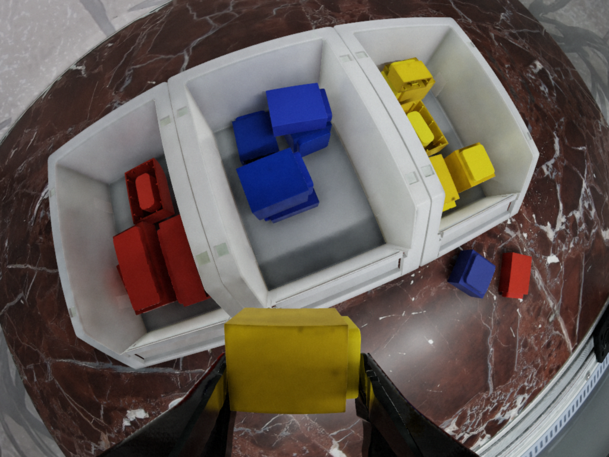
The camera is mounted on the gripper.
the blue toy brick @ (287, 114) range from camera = 17.2 cm
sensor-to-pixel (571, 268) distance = 21.5 cm
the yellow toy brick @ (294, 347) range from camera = 7.6 cm
